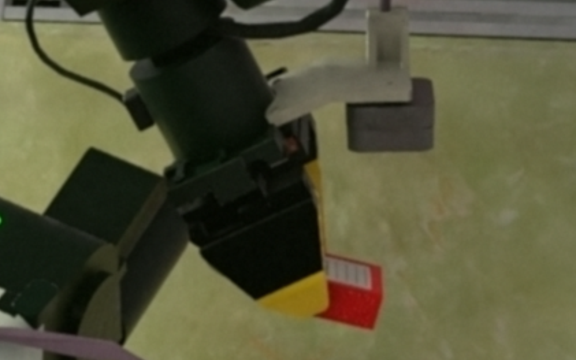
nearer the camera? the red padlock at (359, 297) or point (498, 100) the red padlock at (359, 297)
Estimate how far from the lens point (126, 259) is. about 1052mm
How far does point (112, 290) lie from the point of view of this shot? about 978mm
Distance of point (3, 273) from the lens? about 941mm
